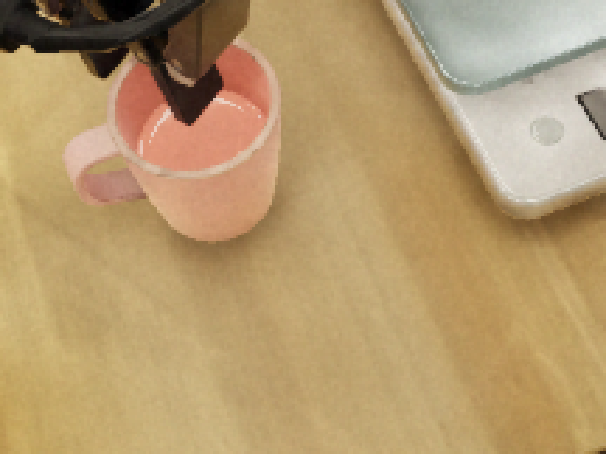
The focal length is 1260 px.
The 3D distance between point (29, 119) and point (312, 71) comes to 0.12 m.
Point (29, 119) appears at a camera distance of 0.53 m.
As far as I can tell, point (312, 71) is 0.53 m from the camera.
From where the picture was taken, point (531, 1) is about 0.51 m away.
The camera is separated from point (312, 413) by 0.46 m.
Between point (573, 379) and point (276, 35), the object deeper in the scene is point (276, 35).
